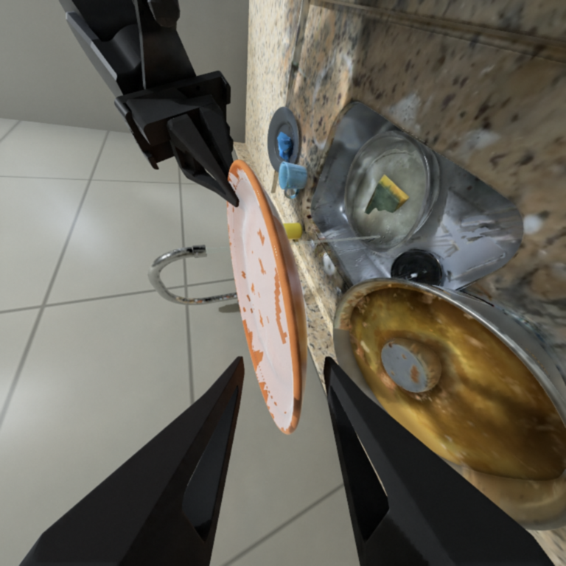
From the viewpoint of this photo, the light blue mug at pixel (292, 177) is 53.9cm away.
The segment joining the light blue mug at pixel (292, 177) and pixel (468, 206) has a length of 42.8cm.
Seen from the camera, of the orange-rimmed plate at pixel (276, 360) and the bowl at pixel (374, 161) the further one is the bowl.
